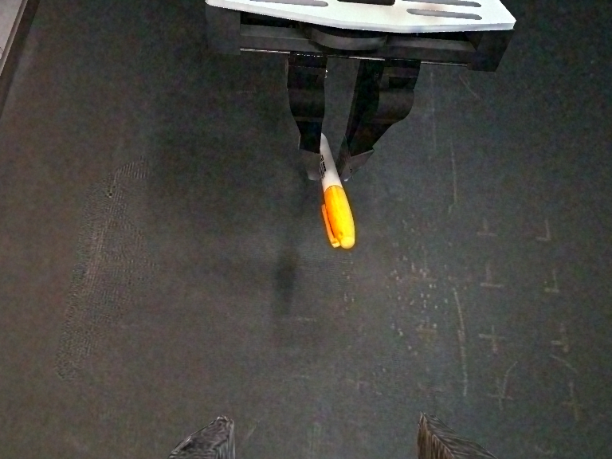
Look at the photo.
From the fingertips, how far forward (along the gripper axis) is the orange cylinder seen at <340, 207>, in m?
0.133
lateral offset of the orange cylinder seen at <340, 207> from the gripper fingers, in m?
0.014 to the right
For alignment with pixel <291, 209>, would you move the gripper left or right?
left
Give the along-axis distance from the fingertip plane to pixel <450, 398>. Measure in m.
0.139
left/right distance from the fingertips to pixel <456, 103>
Measure in m.
0.131 to the right
